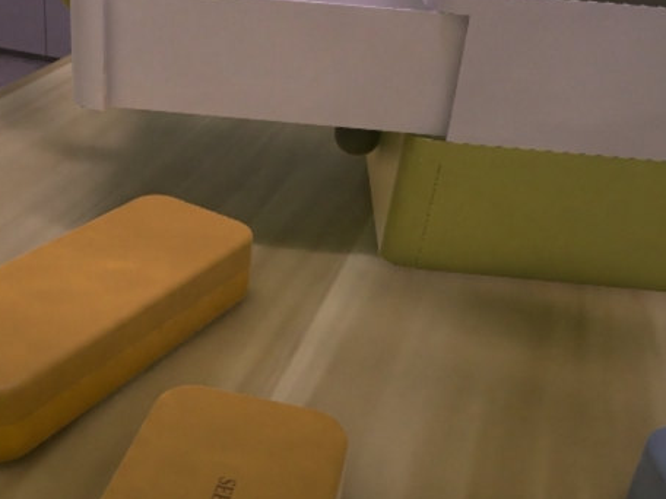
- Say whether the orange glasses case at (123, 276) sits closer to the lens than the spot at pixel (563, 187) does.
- yes
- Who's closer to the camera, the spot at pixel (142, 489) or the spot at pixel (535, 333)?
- the spot at pixel (142, 489)
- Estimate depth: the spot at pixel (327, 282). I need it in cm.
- 44.6 cm
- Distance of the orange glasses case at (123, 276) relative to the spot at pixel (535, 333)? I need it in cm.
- 19.2 cm
